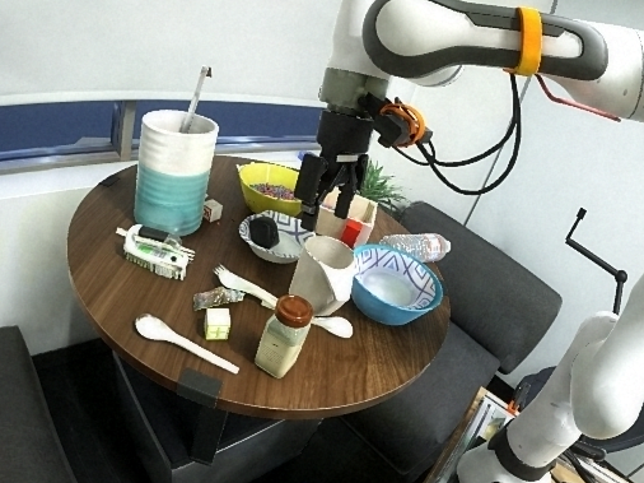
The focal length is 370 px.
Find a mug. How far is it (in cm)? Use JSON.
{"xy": [327, 274], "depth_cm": 51.0}
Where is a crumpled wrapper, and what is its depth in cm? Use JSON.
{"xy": [210, 297], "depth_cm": 52.2}
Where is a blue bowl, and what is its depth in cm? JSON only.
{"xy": [376, 310], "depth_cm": 56.2}
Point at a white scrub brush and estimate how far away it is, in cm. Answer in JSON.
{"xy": [147, 251], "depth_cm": 53.4}
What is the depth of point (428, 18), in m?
0.307
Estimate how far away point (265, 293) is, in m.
0.564
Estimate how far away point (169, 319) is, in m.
0.471
